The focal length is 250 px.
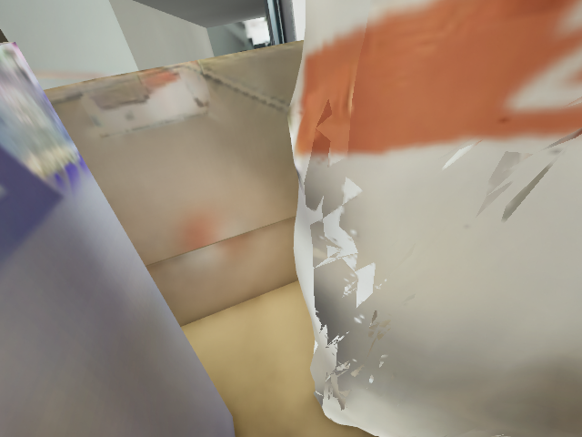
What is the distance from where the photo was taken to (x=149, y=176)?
214mm

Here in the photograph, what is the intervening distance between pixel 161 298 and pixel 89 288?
2.48 inches

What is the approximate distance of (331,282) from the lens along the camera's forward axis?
0.110 meters

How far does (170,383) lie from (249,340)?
0.166 meters

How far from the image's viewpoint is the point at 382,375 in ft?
0.414

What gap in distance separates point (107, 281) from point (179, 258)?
176mm

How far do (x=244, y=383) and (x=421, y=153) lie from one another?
0.258m

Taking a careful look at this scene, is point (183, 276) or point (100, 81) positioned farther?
point (183, 276)

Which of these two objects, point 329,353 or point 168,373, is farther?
point 329,353

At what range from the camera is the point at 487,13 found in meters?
0.045

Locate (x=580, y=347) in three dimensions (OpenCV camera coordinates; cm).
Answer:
(9.1, 4.0, 7.9)

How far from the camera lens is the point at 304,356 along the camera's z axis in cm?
25.0

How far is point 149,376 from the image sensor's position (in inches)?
3.96

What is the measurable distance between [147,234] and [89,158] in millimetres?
77

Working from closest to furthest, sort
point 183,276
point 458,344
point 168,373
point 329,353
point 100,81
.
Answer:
1. point 458,344
2. point 168,373
3. point 329,353
4. point 100,81
5. point 183,276

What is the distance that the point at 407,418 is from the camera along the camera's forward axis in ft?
0.490

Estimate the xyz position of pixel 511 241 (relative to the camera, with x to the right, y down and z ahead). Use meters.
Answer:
(0.057, 0.006, 0.065)

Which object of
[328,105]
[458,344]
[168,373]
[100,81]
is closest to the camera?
[328,105]

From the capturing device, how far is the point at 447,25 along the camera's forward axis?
4.8cm

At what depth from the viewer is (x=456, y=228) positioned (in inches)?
2.75

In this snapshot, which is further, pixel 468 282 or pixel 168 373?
pixel 168 373

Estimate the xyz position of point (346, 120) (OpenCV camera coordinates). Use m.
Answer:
(0.015, -0.026, 0.067)

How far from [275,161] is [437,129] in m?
0.193
